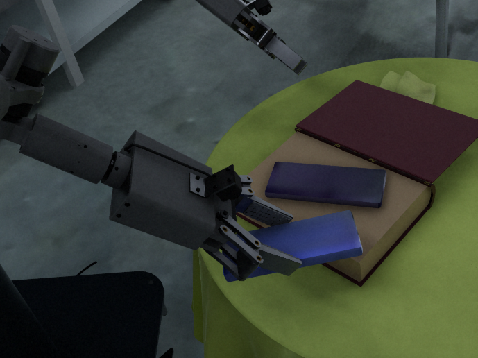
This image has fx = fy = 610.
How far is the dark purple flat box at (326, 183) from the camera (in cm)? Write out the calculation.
True span ≈ 15.0 cm
Edge pixels: (269, 178), (384, 189)
Span in pixels = √((384 - 269)² + (189 - 178)²) = 116 px
Depth = focal length · true span / span in pixels = 610 · 15.0 / 116 = 78.9 cm
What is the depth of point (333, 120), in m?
0.897
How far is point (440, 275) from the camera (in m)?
0.717
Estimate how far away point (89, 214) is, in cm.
197.7
